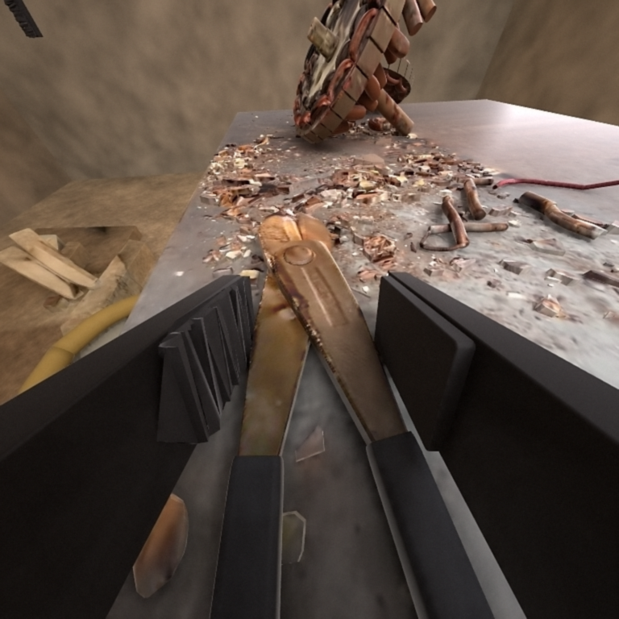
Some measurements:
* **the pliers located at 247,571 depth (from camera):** 4 centimeters.
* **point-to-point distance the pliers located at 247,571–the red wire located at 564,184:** 30 centimeters.
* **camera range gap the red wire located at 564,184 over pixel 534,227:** 4 centimeters.
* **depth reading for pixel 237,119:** 41 centimeters.
